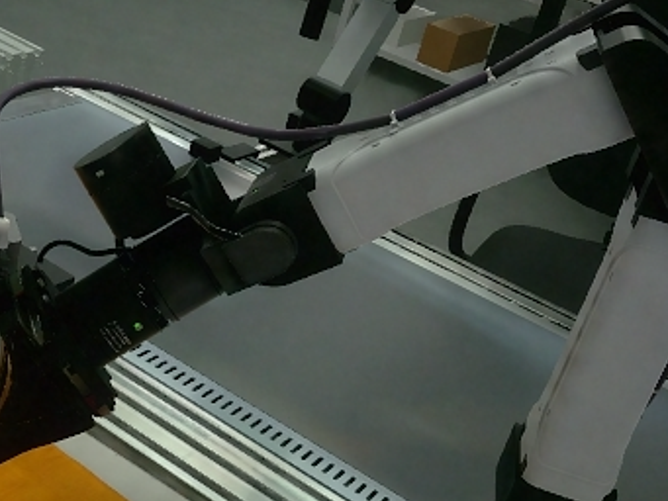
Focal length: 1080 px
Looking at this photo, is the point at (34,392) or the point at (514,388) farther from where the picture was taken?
point at (514,388)
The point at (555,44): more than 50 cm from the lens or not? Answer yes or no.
yes
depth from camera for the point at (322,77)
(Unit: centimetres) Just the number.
152.0
